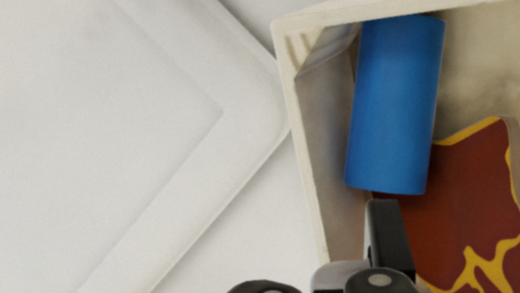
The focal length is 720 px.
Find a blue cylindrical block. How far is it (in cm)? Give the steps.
Location: (403, 124)
Edges: (353, 97), (435, 107)
Size in pixels = √((435 − 353)² + (107 − 97)²) = 83 px
Physical size ≈ 2.9 cm
Distance = focal length × physical size ÷ size in pixels = 720 × 2.9 ÷ 83 = 25.2 cm
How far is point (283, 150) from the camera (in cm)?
31.1
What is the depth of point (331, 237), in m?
0.249
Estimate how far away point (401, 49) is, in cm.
24.3
